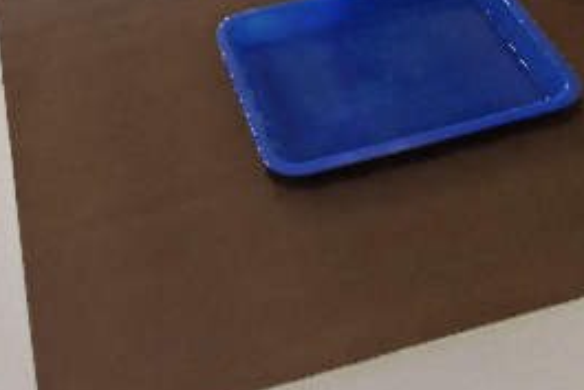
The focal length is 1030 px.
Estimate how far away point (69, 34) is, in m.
1.226
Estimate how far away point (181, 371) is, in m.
0.875
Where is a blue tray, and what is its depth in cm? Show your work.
Position in the image: (435, 58)
Edge pixels: (240, 102), (539, 27)
Size in pixels = √((539 - 240)² + (102 - 27)²) = 308 px
Physical size ≈ 33.4 cm
Distance = focal length · physical size / size in pixels = 1030 · 33.4 / 308 = 111.7 cm
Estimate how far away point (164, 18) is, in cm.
123.3
